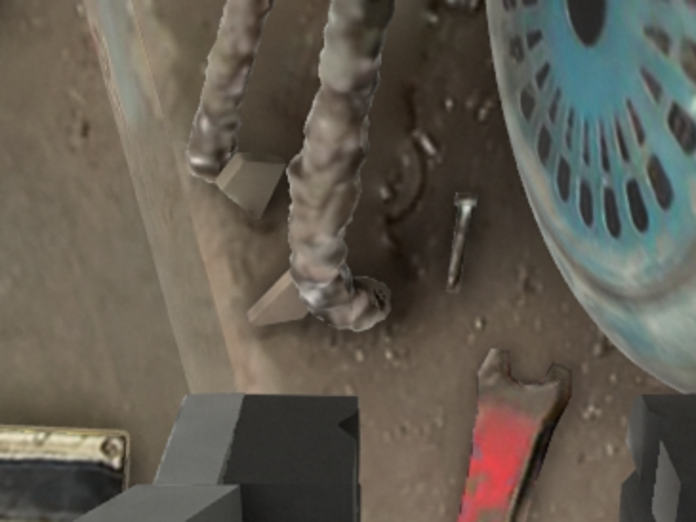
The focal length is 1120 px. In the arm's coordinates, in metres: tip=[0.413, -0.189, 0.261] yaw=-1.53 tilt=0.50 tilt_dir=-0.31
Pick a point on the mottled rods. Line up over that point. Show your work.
Mottled rods: at (323, 172)
Going straight down, the gripper lands at: (258, 404)
Error right in the picture ≈ 0.015 m
Error up in the picture ≈ 0.071 m
Picture right, in the arm's axes = (cos(yaw), sin(yaw)) = (cos(-1.53), sin(-1.53)) = (0.041, -0.999)
Picture up, in the arm's axes = (-sin(yaw), cos(yaw)) = (0.999, 0.041)
Move = error right × picture right + error up × picture up = 0.015 × (0.041, -0.999) + 0.071 × (0.999, 0.041) = (0.072, -0.012) m
Goal = tip + move = (0.413, -0.189) + (0.072, -0.012) = (0.485, -0.201) m
Distance to move = √(0.072² + (-0.012)²) = 0.073 m
Lined up already (within 0.02 m)? 0.073 ≥ 0.02, so no
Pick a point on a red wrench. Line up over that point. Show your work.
Red wrench: at (525, 414)
Going straight down, the gripper lands at: (258, 404)
Error right in the picture ≈ 0.097 m
Error up in the picture ≈ -0.004 m
Picture right, in the arm's axes = (cos(yaw), sin(yaw)) = (cos(-1.53), sin(-1.53)) = (0.041, -0.999)
Picture up, in the arm's axes = (-sin(yaw), cos(yaw)) = (0.999, 0.041)
Move = error right × picture right + error up × picture up = 0.097 × (0.041, -0.999) + (-0.004) × (0.999, 0.041) = (0.000, -0.097) m
Goal = tip + move = (0.413, -0.189) + (0.000, -0.097) = (0.413, -0.286) m
Distance to move = √(0.000² + (-0.097)²) = 0.097 m
Lined up already (within 0.02 m)? 0.097 ≥ 0.02, so no
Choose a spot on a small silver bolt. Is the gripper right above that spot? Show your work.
Small silver bolt: at (468, 199)
Going straight down, the gripper lands at: (258, 404)
Error right in the picture ≈ 0.074 m
Error up in the picture ≈ 0.074 m
Picture right, in the arm's axes = (cos(yaw), sin(yaw)) = (cos(-1.53), sin(-1.53)) = (0.041, -0.999)
Picture up, in the arm's axes = (-sin(yaw), cos(yaw)) = (0.999, 0.041)
Move = error right × picture right + error up × picture up = 0.074 × (0.041, -0.999) + 0.074 × (0.999, 0.041) = (0.077, -0.071) m
Goal = tip + move = (0.413, -0.189) + (0.077, -0.071) = (0.490, -0.260) m
Distance to move = √(0.077² + (-0.071)²) = 0.105 m
Lined up (within 0.02 m)? 0.105 ≥ 0.02, so no
